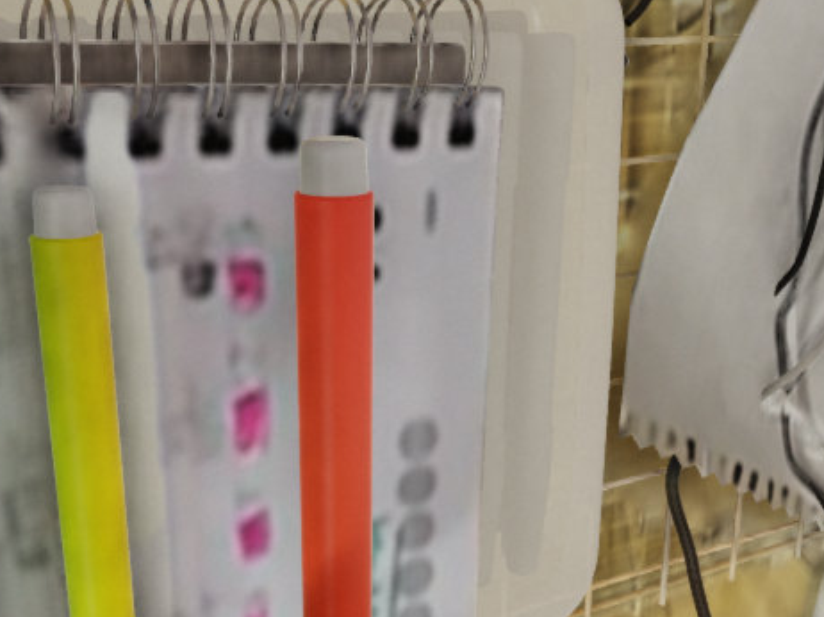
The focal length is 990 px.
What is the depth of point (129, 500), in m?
0.187
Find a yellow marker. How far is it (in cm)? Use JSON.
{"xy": [57, 236], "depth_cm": 15.7}
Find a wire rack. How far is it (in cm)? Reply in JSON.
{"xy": [578, 614], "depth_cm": 35.2}
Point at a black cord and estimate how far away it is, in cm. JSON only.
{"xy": [685, 537], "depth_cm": 34.3}
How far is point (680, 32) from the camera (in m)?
0.319
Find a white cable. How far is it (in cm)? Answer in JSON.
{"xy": [778, 386], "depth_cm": 33.7}
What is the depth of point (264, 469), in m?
0.199
